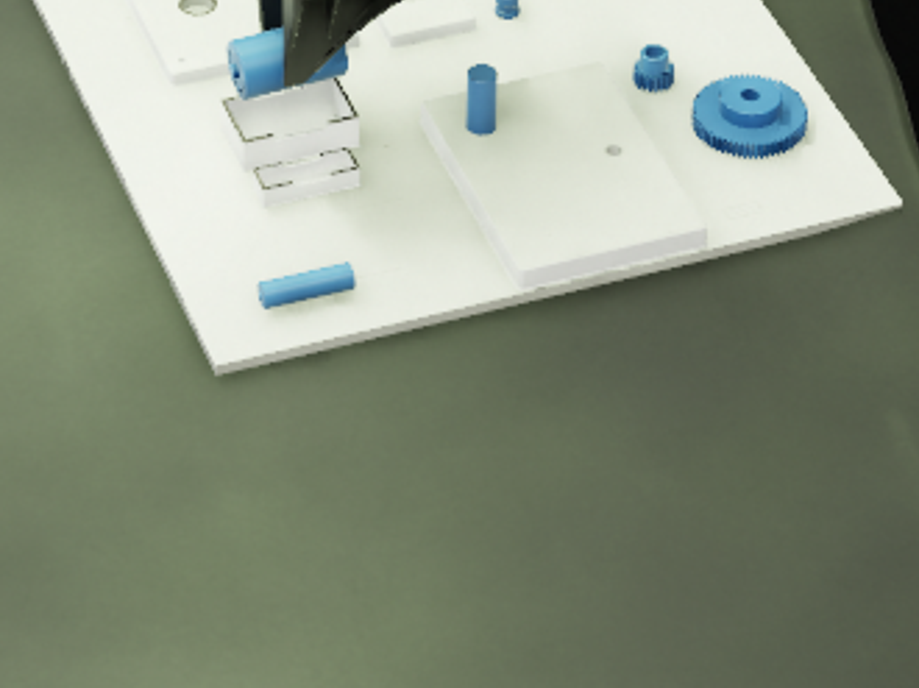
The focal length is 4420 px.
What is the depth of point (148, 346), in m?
2.268
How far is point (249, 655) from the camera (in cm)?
209.4
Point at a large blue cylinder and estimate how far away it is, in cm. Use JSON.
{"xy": [260, 68], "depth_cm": 233.9}
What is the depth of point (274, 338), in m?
2.261
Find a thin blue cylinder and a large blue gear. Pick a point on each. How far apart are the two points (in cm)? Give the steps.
Thin blue cylinder: pixel (343, 279), depth ≈ 228.0 cm
Large blue gear: pixel (747, 112), depth ≈ 237.2 cm
Gap in the image plane ≈ 23.3 cm
Depth gap = 237.2 - 228.0 = 9.2 cm
Straight-line distance = sqrt(gap in the image plane^2 + depth gap^2) = sqrt(23.3^2 + 9.2^2) = 25.1 cm
